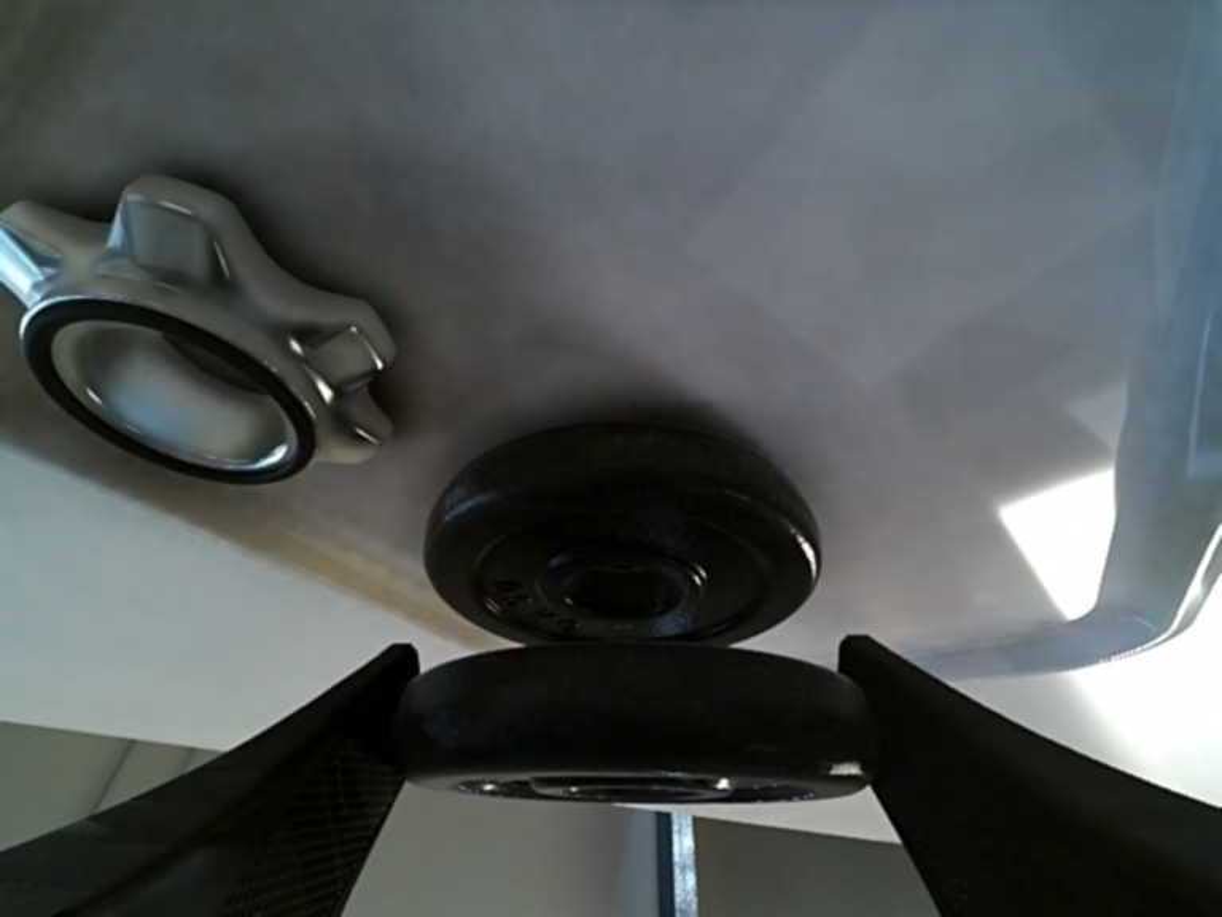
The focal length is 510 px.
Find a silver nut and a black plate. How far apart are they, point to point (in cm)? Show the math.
Silver nut: at (214, 276), depth: about 6.4 cm
Black plate: at (524, 744), depth: about 6.8 cm
Gap across the image: about 7.2 cm
Depth gap = 6.8 - 6.4 = 0.4 cm
Total distance = sqrt(gap across the image^2 + depth gap^2) = sqrt(7.2^2 + 0.4^2) = 7.2 cm
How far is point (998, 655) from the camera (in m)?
0.171
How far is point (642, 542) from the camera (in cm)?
10.6
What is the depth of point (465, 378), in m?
0.089
